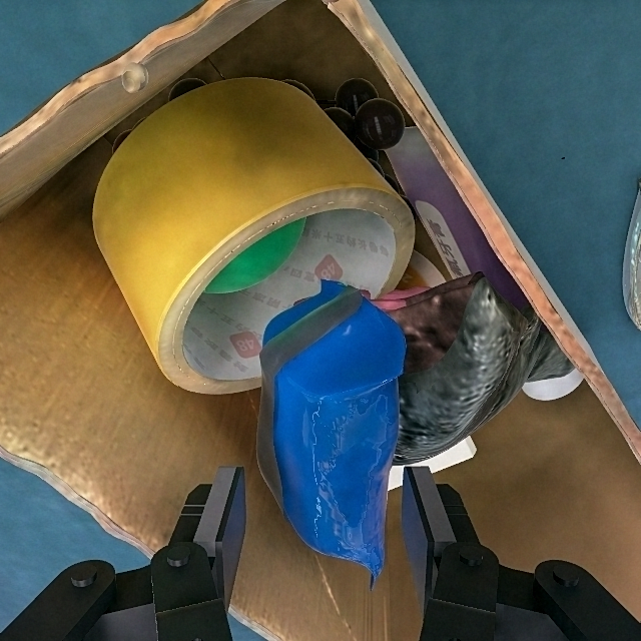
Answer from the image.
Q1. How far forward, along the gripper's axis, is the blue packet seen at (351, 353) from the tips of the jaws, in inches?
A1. approx. 0.3in

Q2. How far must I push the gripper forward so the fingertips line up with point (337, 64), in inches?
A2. approx. 4.2in

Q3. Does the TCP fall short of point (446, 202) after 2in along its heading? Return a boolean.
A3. true

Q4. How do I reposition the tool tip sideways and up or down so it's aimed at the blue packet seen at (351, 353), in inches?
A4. right by 0.3in / up by 1.7in

